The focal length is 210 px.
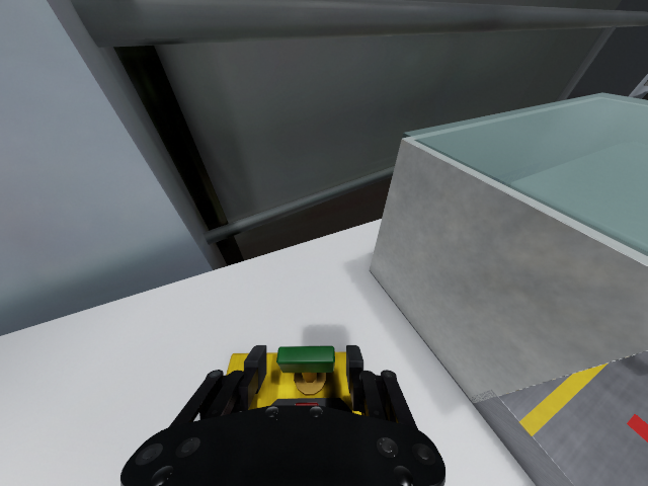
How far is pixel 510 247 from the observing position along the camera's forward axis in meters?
0.112

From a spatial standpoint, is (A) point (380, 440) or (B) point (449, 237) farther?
(B) point (449, 237)

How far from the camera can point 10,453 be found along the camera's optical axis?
0.157 m

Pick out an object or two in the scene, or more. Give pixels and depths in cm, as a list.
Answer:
- green block handle (308, 374): 13.9 cm

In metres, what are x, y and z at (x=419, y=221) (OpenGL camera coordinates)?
(0.074, 0.017, -0.165)

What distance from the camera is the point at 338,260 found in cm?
28.2

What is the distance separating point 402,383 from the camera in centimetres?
18.7

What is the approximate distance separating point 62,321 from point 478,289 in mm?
390

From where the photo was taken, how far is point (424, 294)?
187mm

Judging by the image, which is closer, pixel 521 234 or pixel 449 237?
pixel 521 234

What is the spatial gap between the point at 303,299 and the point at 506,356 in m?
0.176

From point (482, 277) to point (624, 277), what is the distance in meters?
0.055

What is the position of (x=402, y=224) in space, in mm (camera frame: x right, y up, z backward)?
(68, 16, -184)

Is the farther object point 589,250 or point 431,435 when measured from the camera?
point 431,435

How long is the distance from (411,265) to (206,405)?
0.170m

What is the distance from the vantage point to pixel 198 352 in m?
0.204

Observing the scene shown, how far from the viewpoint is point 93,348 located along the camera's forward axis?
0.207 m

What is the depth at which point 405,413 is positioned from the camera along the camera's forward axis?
81 mm
